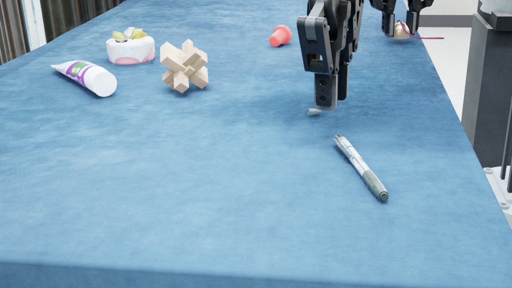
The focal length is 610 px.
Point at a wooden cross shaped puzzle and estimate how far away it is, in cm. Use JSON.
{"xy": [194, 68], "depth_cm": 75.9}
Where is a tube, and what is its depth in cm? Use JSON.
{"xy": [70, 69], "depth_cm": 81.2}
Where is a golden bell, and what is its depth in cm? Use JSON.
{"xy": [399, 32], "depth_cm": 97.2}
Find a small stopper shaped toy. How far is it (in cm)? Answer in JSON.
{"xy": [274, 39], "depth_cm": 97.3}
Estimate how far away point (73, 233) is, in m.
0.464
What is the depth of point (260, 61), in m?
0.906
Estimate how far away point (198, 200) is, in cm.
50.9
